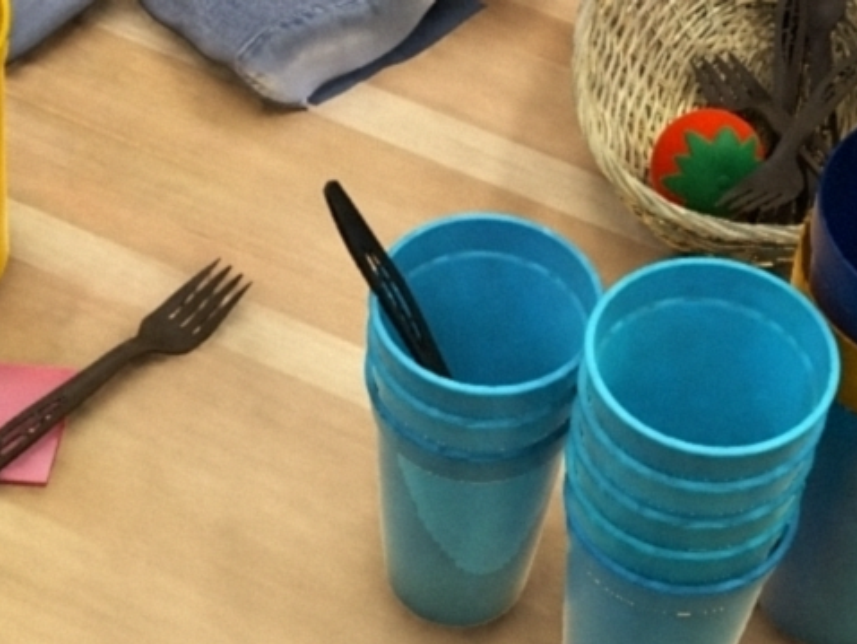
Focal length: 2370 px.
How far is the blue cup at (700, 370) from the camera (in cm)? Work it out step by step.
True size ≈ 7.5 cm
Edge pixels: (586, 370), (838, 370)
Size in the image = 838 - 586 = 252 px
Depth = focal length * true size / size in the image = 2370 * 7.5 / 252 = 70.5 cm
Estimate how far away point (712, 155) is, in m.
0.94
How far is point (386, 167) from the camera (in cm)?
99.6
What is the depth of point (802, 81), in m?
1.00
